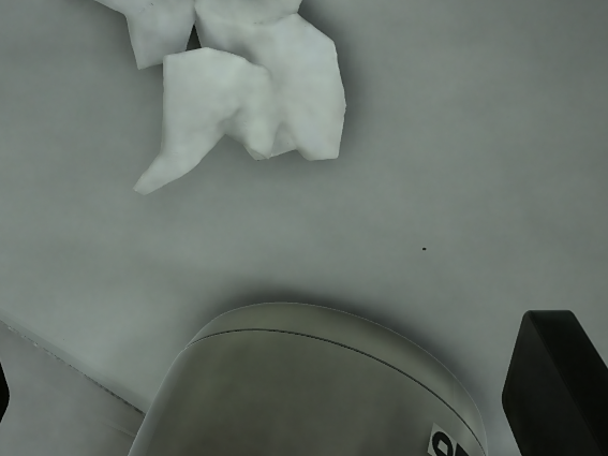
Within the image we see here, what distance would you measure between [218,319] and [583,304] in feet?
0.511

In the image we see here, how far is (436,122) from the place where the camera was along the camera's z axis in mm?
212

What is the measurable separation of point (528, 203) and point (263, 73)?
3.89 inches

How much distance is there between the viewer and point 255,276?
0.291 metres

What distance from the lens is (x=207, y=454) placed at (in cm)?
23.6

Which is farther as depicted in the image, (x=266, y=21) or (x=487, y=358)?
(x=487, y=358)

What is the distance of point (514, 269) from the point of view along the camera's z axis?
0.242 m

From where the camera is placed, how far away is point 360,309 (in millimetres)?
283

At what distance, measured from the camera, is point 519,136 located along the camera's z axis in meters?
0.206

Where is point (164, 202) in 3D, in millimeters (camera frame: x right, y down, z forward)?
(-61, -11, 278)

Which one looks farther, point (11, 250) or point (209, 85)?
point (11, 250)

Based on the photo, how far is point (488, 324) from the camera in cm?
26.5

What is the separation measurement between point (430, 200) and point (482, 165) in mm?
23

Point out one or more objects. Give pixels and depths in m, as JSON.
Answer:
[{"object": "crumpled white tissue", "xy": [250, 97], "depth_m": 0.193}]

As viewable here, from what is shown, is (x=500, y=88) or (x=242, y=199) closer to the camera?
(x=500, y=88)

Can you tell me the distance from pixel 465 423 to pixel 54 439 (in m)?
0.250

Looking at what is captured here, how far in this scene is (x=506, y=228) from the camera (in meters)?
0.231

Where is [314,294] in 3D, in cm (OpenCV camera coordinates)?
(0.5, 2.9, 28.7)
